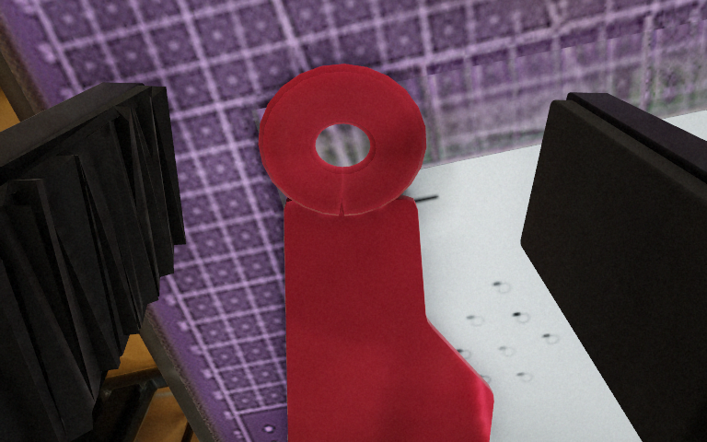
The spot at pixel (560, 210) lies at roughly 7.3 centimetres from the camera.
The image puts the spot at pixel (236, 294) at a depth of 14.1 centimetres.
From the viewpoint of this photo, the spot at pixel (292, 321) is 13.9 centimetres away.
